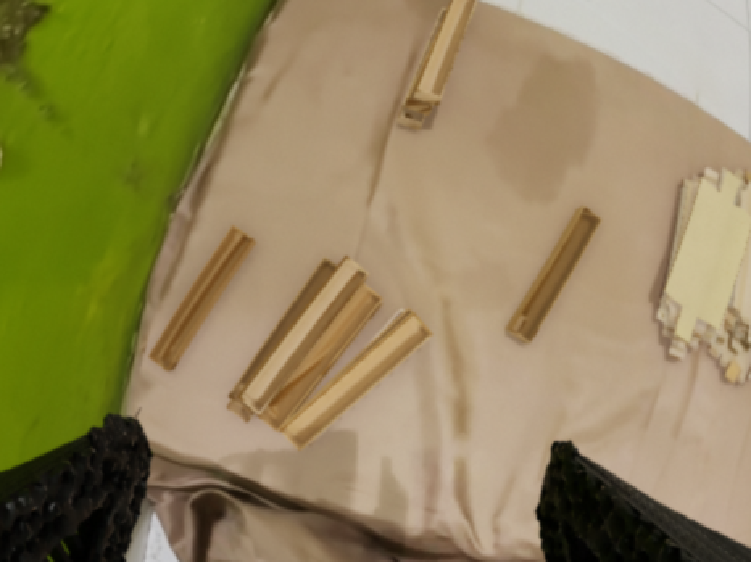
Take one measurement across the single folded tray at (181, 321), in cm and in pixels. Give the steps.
True size ~ 13.6 cm
Edges: (158, 365), (244, 233)
Size in pixels = sqrt((244 - 158)**2 + (365 - 233)**2) = 158 px
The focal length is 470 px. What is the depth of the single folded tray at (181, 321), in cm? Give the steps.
Depth = focal length * true size / size in pixels = 470 * 13.6 / 158 = 40.5 cm
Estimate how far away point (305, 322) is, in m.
0.36
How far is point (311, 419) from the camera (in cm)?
36.3
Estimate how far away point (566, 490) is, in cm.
8.7
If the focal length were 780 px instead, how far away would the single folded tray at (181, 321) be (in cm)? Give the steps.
Depth = focal length * true size / size in pixels = 780 * 13.6 / 158 = 67.1 cm
